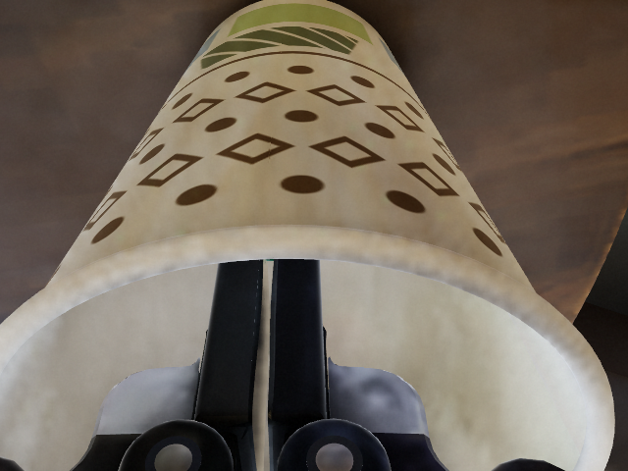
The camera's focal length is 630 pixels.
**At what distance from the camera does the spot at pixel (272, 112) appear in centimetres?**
9 cm

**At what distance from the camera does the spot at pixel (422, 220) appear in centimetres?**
7 cm

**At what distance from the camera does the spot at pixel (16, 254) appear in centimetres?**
21 cm

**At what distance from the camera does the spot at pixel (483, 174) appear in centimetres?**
19 cm

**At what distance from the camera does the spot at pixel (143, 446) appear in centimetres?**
7 cm

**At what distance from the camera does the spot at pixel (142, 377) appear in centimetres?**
8 cm

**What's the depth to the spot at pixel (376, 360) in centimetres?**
14 cm

